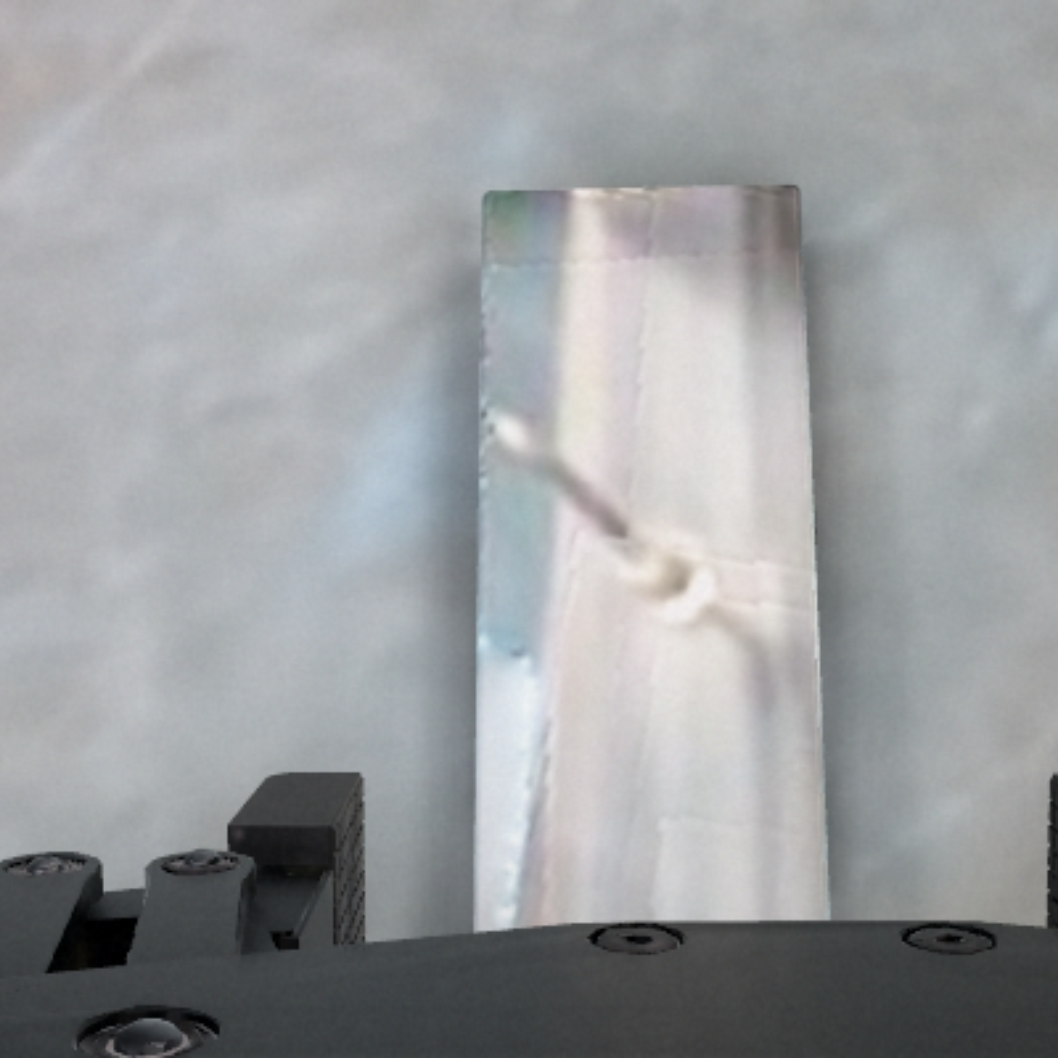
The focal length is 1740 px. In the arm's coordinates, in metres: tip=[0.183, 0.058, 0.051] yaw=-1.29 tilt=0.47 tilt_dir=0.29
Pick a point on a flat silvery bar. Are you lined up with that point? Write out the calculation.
Flat silvery bar: pixel (644, 514)
Going straight down, the gripper lands at: (694, 927)
Gap right in the picture ~ -0.005 m
Gap up in the picture ~ 0.041 m
Picture right, in the arm's axes = (cos(yaw), sin(yaw)) = (cos(-1.29), sin(-1.29)) = (0.277, -0.961)
Picture up, in the arm's axes = (-sin(yaw), cos(yaw)) = (0.961, 0.277)
Move = gap right * picture right + gap up * picture up = -0.005 * (0.277, -0.961) + 0.041 * (0.961, 0.277) = (0.038, 0.016) m
Goal = tip + move = (0.183, 0.058) + (0.038, 0.016) = (0.221, 0.074) m
Length of the move = sqrt(0.038**2 + 0.016**2) = 0.041 m
Lined up (within 0.02 m)? 0.041 >= 0.02, so no
